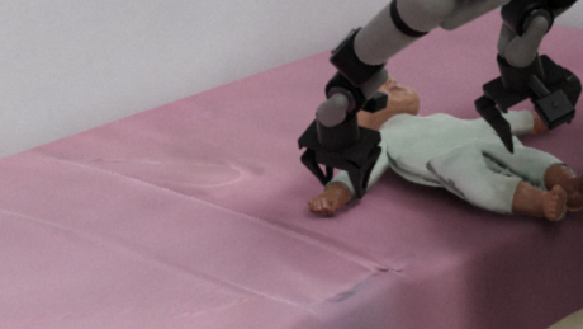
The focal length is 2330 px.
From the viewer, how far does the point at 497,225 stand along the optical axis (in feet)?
10.518

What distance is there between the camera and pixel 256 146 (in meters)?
3.575

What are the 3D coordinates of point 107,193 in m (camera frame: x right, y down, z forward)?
(-0.269, 0.043, 3.397)

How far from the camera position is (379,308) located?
3008 mm

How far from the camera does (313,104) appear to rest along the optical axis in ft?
12.319

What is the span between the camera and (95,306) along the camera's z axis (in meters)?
3.010

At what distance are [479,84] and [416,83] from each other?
4.12 inches

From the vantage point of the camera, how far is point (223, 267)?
3115 millimetres

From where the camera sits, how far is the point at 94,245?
10.535 feet

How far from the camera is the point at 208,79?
3.883m

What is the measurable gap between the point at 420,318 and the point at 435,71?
898mm

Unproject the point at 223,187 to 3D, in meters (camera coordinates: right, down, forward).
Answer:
(-0.099, 0.033, 3.411)

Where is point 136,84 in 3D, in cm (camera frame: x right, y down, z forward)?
(-25.2, -13.0, 377.6)

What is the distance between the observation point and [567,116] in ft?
10.290

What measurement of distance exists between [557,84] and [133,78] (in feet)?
2.751

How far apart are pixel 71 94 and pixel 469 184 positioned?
0.759 m

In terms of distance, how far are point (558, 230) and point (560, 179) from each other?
70 millimetres
